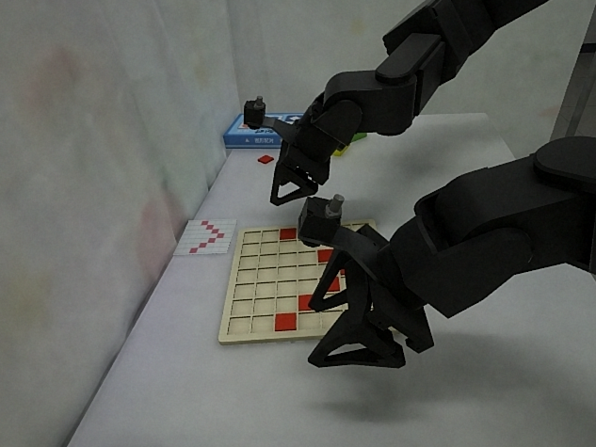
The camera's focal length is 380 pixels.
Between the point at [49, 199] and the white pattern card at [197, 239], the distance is 28.1 cm.
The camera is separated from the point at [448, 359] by 42.3 cm.
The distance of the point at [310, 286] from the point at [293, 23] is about 78.2 cm.
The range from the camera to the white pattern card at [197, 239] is 63.8 cm.
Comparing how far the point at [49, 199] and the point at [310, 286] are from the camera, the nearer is the point at [49, 199].
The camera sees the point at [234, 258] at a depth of 58.2 cm.
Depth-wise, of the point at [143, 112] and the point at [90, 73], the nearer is the point at [90, 73].
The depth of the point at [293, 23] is 101.7 cm.
